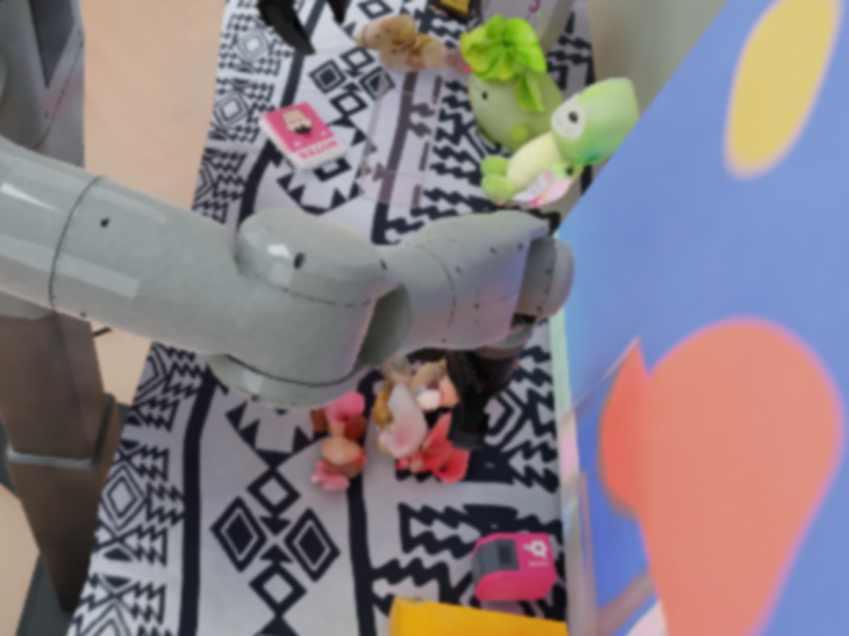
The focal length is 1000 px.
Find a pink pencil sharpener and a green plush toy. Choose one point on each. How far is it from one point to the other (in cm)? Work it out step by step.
Pink pencil sharpener: pixel (503, 556), depth ≈ 103.6 cm
Green plush toy: pixel (553, 169), depth ≈ 135.8 cm
Difference in the image plane ≈ 47.1 cm
Depth difference = 135.8 - 103.6 = 32.2 cm
Total distance = sqrt(difference in the image plane^2 + depth difference^2) = sqrt(47.1^2 + 32.2^2) = 57.1 cm
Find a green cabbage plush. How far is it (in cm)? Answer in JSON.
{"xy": [507, 64], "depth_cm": 138.2}
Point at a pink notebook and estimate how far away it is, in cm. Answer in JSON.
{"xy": [295, 126], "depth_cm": 147.2}
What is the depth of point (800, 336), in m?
0.82
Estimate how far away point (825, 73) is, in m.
0.88
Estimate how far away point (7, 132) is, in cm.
75.4
